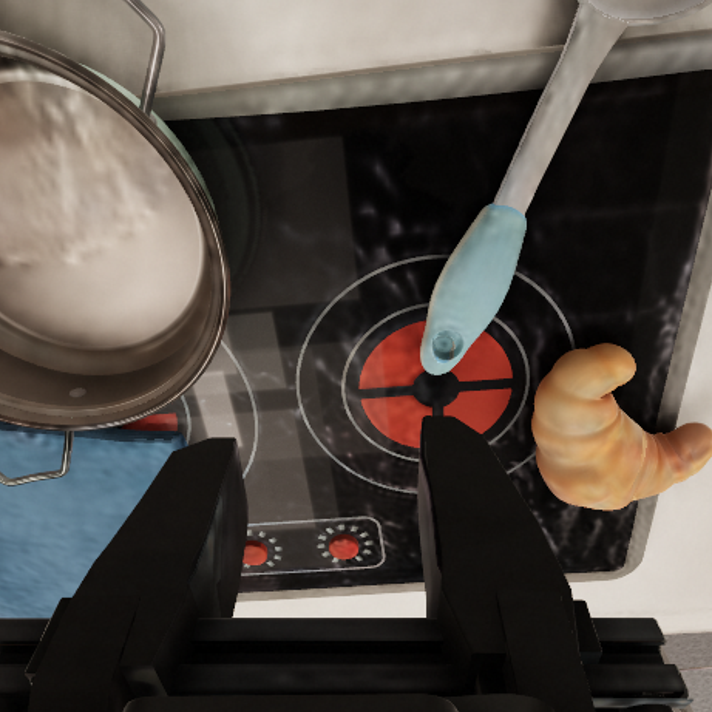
From the lens, pixel <632, 491> is about 7 inches away.
Of pixel <444, 579> and pixel <451, 308>, the more distant from the viewpoint is pixel <451, 308>.
From the lens, pixel <411, 360> is about 7 inches away.
Relative to pixel <635, 627>, pixel <8, 229> is further back by 3 inches.
A straight line from pixel <8, 229> to the orange croissant seen at <575, 408> would be 7 inches long.
The orange croissant seen at <575, 408> lies at roughly 7 inches from the camera.
From where the picture was taken, pixel <342, 241> is about 7 inches away.
